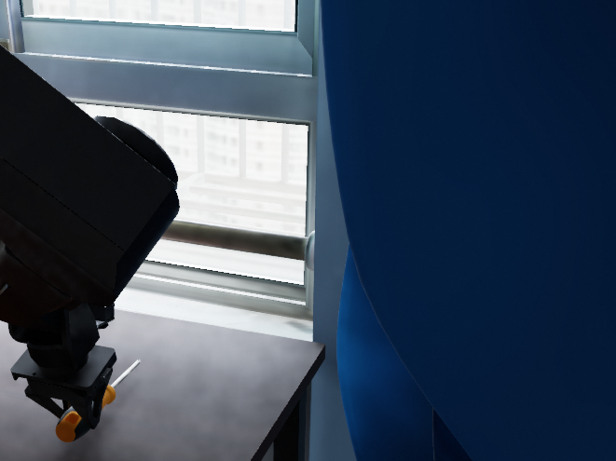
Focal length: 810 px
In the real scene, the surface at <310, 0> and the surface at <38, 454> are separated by 0.727 m, point to point.
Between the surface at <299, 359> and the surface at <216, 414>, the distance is 0.185 m.
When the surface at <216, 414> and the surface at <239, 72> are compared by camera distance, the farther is the surface at <239, 72>.
